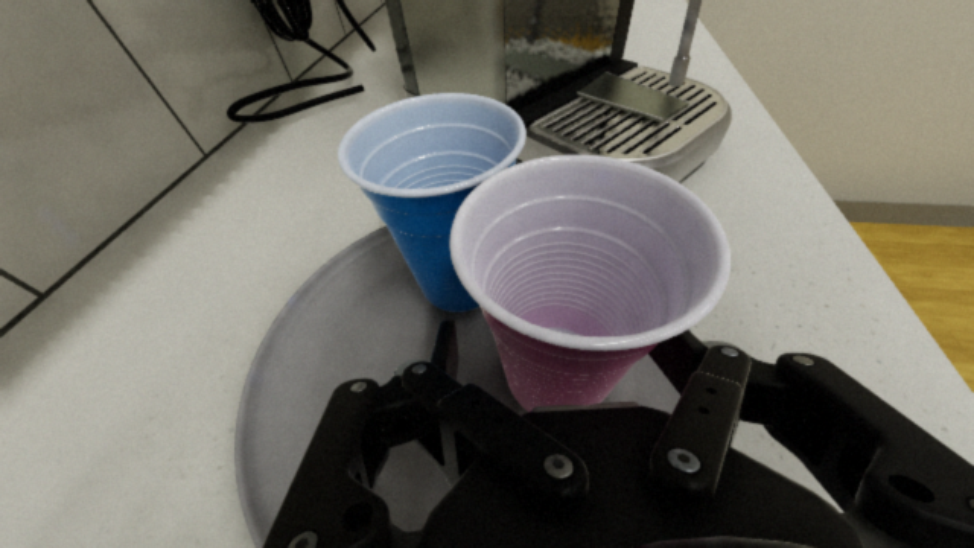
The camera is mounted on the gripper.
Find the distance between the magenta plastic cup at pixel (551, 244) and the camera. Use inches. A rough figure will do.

roughly 7 inches

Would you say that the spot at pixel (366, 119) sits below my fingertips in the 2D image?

no

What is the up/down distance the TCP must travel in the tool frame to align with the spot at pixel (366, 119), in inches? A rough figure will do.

up by 4 inches

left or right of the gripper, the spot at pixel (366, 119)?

left

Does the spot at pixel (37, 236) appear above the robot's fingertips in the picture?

yes

